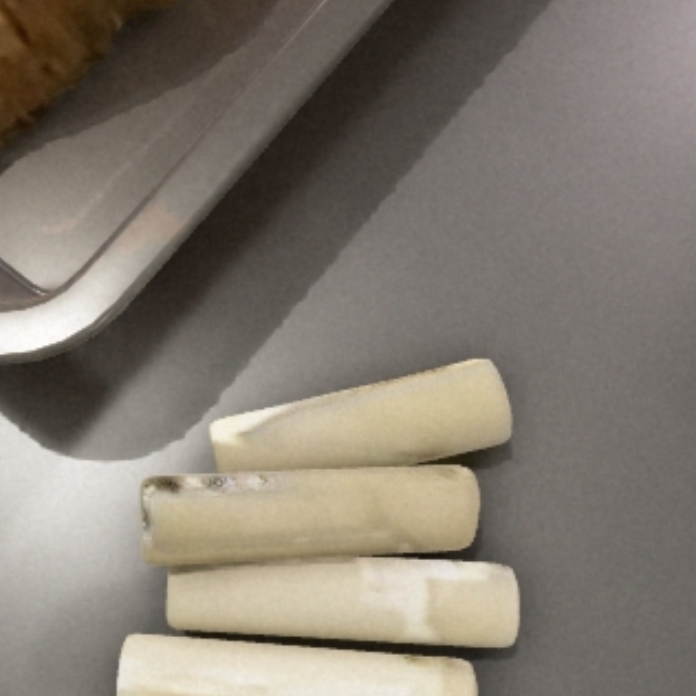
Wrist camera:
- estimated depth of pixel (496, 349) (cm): 19.8
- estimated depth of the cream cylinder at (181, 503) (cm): 14.4
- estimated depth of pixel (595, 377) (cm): 19.9
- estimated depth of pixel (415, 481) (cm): 16.4
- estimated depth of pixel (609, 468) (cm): 19.2
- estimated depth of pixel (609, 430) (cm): 19.5
